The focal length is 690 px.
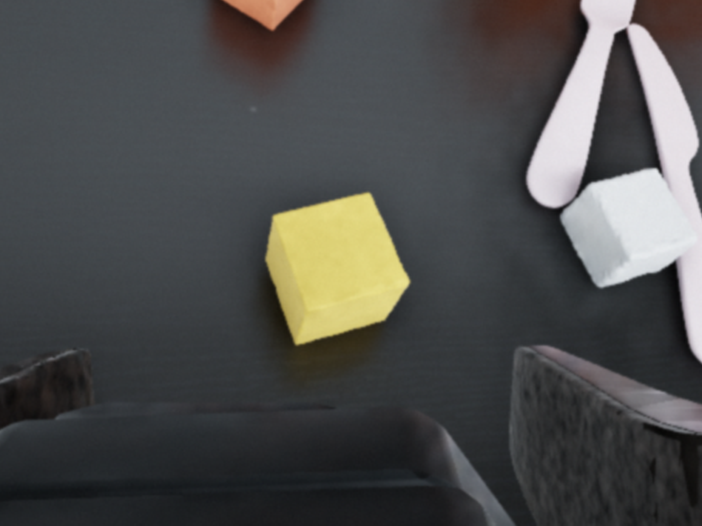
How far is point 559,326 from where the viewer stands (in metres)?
0.264

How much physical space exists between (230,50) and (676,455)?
0.260 metres

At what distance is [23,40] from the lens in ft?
0.899

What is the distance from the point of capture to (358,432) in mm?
27

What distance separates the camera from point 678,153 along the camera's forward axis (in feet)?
1.008

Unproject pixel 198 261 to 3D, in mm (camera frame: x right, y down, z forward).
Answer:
(-55, -1, 248)

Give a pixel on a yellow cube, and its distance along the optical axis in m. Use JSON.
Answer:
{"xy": [309, 249], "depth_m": 0.219}

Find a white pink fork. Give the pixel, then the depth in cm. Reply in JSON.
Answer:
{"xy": [562, 158], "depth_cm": 29.0}

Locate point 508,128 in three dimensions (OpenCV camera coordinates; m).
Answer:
(0.068, -0.058, 0.301)

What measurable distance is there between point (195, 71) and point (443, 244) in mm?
124

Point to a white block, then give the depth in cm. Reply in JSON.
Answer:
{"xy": [622, 225], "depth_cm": 25.7}

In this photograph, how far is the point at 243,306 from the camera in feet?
0.801

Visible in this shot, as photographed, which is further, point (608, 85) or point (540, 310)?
point (608, 85)

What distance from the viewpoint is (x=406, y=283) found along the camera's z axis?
0.726 ft

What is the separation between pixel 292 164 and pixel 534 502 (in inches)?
7.23

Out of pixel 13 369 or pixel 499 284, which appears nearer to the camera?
pixel 13 369

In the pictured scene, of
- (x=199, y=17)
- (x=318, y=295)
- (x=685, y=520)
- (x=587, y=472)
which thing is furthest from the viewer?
(x=199, y=17)

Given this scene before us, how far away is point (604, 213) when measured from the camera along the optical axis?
260mm

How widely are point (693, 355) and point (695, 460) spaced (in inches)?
8.93

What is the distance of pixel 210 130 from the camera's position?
10.72 inches
